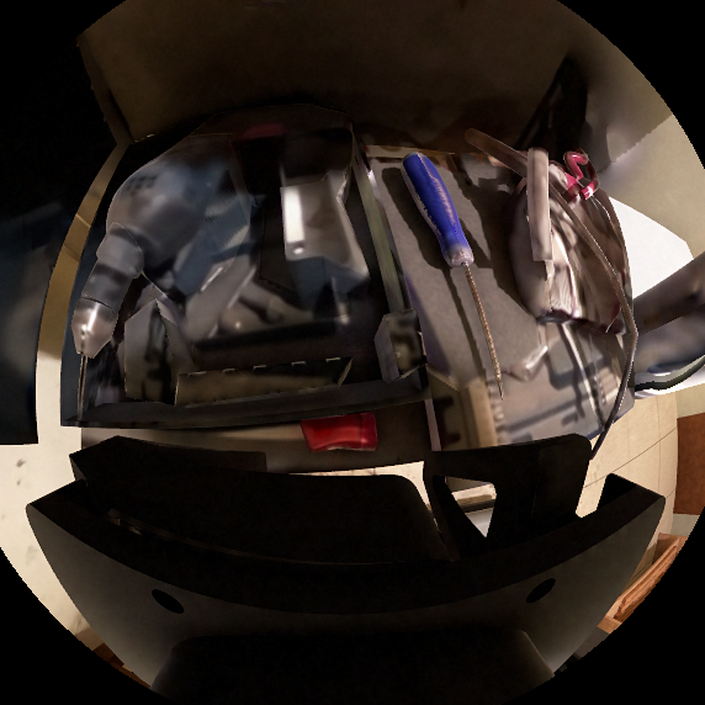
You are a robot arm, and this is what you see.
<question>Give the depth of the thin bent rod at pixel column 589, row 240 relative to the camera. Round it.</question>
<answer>0.14 m.</answer>
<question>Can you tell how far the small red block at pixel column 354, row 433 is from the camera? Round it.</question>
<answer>0.17 m.</answer>
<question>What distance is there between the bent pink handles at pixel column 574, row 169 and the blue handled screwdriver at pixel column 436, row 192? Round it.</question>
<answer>0.13 m.</answer>
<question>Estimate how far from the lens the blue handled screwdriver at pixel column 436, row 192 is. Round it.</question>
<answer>0.17 m.</answer>
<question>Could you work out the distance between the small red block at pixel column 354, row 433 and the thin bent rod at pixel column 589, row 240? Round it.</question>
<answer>0.22 m.</answer>
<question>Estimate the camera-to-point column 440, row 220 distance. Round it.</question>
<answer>0.17 m.</answer>
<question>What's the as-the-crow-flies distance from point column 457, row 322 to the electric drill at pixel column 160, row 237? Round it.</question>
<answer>0.22 m.</answer>
